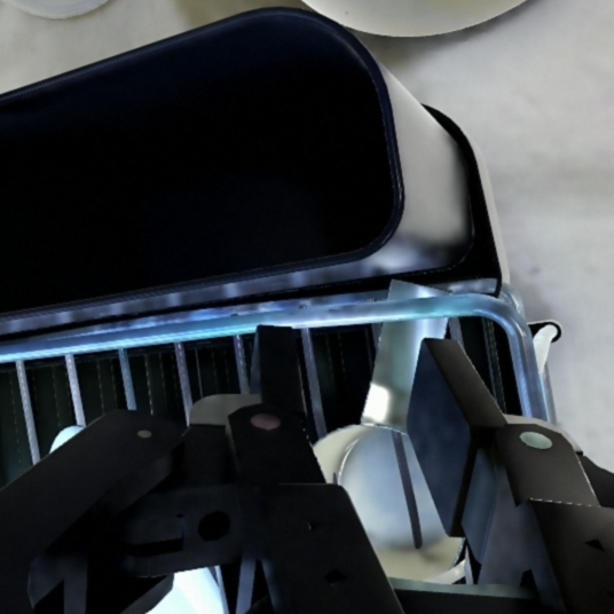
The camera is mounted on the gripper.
How much left-right adjustment before the fingers are lined up with the spot at pixel (563, 223)? Answer: 4 inches right
Camera-to-spot at pixel (563, 223) range? Answer: about 13 inches
Is the fingertip distance to the spot at pixel (163, 262) shorter than 10 inches? Answer: yes
